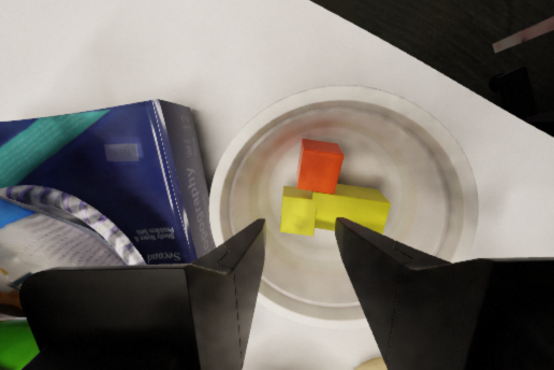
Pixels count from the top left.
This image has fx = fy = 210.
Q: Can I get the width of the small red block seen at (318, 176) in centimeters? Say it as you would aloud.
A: three centimetres
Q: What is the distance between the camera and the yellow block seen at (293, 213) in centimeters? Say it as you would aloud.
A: fifteen centimetres
